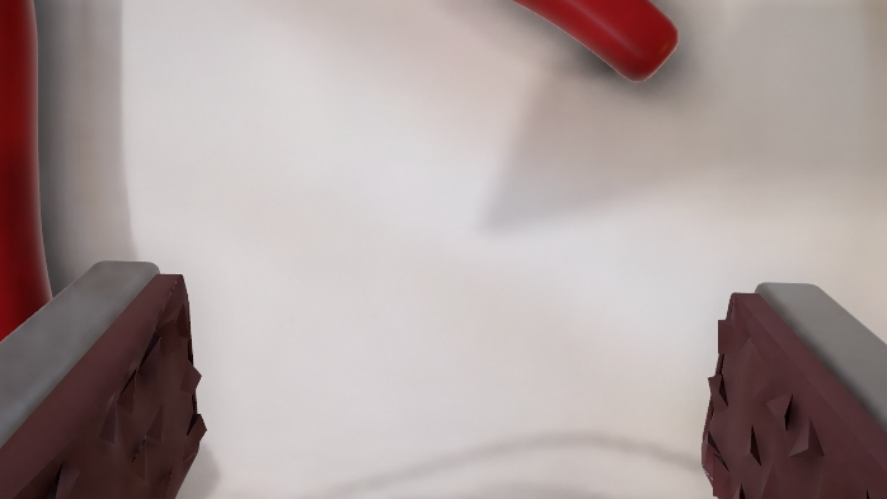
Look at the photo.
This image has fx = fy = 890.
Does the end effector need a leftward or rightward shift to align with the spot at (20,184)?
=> left
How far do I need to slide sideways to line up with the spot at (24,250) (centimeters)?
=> 5.0 to the left
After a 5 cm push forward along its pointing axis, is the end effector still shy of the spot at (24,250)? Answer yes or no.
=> No
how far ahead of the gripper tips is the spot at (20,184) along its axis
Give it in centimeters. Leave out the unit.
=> 3.4
